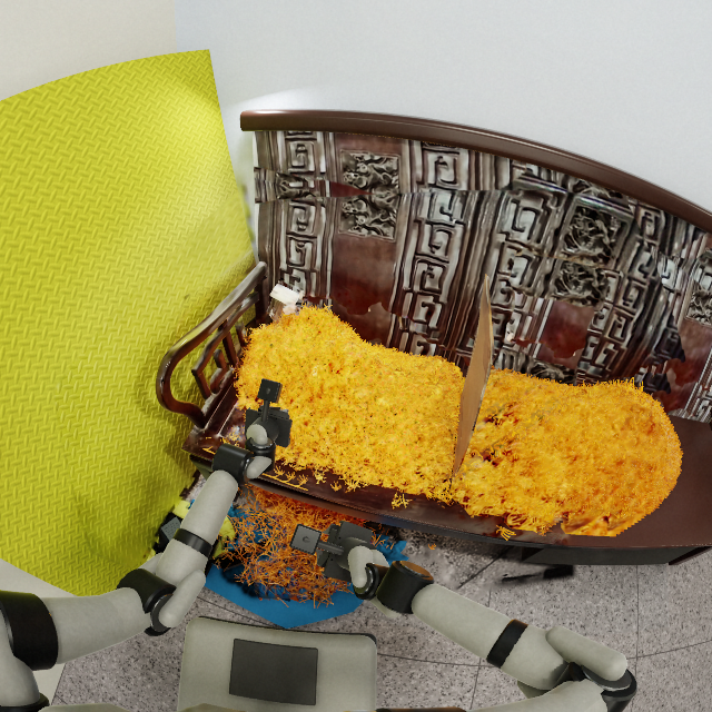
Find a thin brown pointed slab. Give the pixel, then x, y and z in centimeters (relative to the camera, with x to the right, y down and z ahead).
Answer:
(476,373), at (25.8, 3.7, 75.5)

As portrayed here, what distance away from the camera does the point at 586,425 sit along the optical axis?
0.843 m

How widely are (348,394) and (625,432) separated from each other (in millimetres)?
771

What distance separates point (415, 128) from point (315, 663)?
4.135 ft

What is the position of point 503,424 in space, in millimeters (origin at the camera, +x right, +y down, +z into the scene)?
(385, 179, 897)

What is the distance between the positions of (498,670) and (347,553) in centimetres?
76.6

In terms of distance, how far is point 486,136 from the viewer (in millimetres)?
715

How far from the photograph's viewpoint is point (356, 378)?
2.741ft

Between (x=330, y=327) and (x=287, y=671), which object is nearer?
(x=287, y=671)

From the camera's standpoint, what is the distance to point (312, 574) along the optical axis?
0.905 m

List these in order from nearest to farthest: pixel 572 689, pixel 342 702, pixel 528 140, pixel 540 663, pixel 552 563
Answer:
pixel 572 689 → pixel 540 663 → pixel 342 702 → pixel 528 140 → pixel 552 563

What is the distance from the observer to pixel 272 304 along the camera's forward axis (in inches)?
41.89

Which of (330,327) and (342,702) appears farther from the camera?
(330,327)

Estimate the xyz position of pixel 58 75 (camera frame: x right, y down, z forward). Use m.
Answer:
(-0.635, -0.599, 0.430)

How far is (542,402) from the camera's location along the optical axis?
916 mm

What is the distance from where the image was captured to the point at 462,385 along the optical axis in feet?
3.349

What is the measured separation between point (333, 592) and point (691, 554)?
1.270 meters

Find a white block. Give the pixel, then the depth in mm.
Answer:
(280, 298), 1033 mm

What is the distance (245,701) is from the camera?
54.2 centimetres
